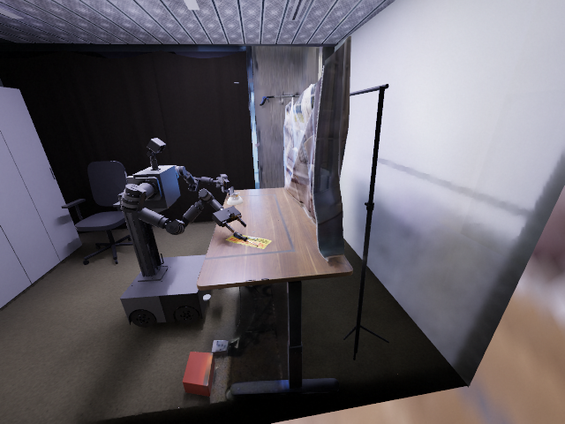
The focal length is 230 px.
Compute the norm of the vector from the surface at (x=540, y=65) to the surface at (x=251, y=202). A rough figure will do. Reply in plain English.
Answer:
Close to 1.8 m.
So how far away from us is the yellow bumper sticker at pixel (x=260, y=244) in this picture? A rough figure will do. Reply in plain English.
Answer:
Depth: 1.4 m.
The surface at (x=470, y=60): more than 0.74 m from the lens or not? Reply YES or NO.
Answer:
YES.
So how far away from us is the surface at (x=311, y=395) in this picture? A rough figure will do. Reply in plain English.
Answer:
1.4 m, roughly.
Check if the surface at (x=449, y=273) is closer to camera than the surface at (x=199, y=324). Reply YES or NO.
Answer:
YES.
What's the depth to the surface at (x=540, y=65)? A rough figure will do. Reply in plain English.
Answer:
Its depth is about 1.0 m.
